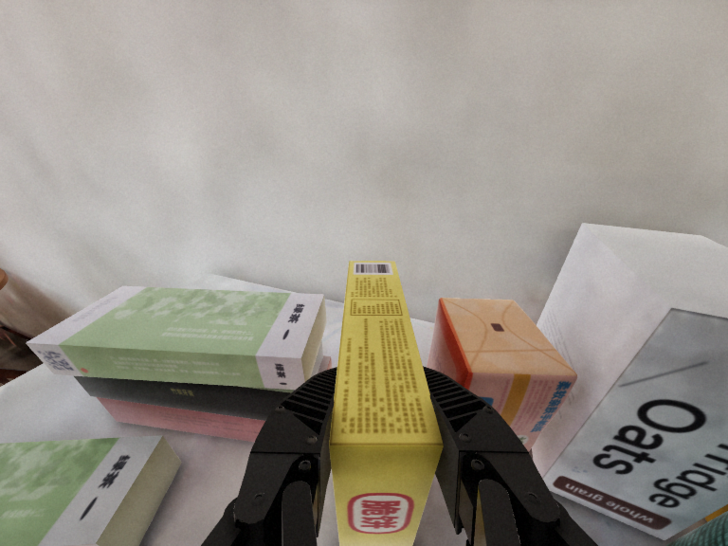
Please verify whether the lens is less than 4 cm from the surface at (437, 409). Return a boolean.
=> false
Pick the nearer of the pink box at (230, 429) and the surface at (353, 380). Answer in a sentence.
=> Between the pink box at (230, 429) and the surface at (353, 380), the one more in the foreground is the surface at (353, 380).
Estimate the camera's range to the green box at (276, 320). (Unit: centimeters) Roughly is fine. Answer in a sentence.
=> From the lens, the green box at (276, 320) is about 18 cm away.
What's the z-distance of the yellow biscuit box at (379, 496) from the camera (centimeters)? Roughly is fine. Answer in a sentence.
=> The depth at the yellow biscuit box at (379, 496) is 11 cm.
